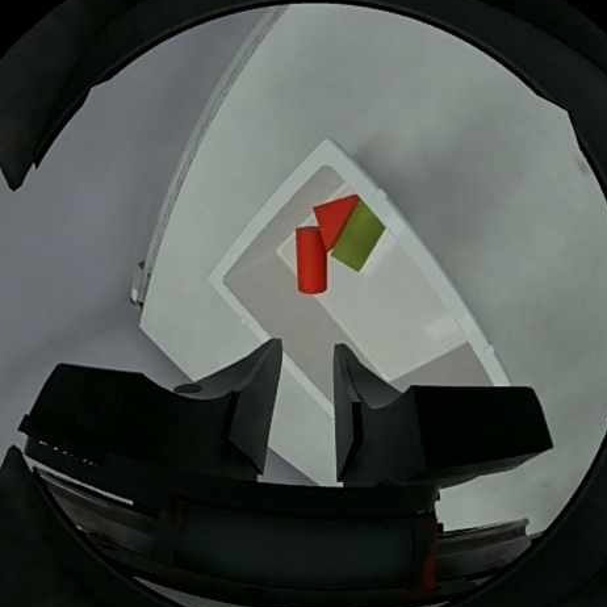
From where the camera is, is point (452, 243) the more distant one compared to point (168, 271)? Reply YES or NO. NO
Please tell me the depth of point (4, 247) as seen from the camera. 17.6 cm
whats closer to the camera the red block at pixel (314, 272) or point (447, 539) point (447, 539)
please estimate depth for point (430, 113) 16.3 cm
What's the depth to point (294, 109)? 19.9 cm
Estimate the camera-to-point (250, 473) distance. 9.7 cm
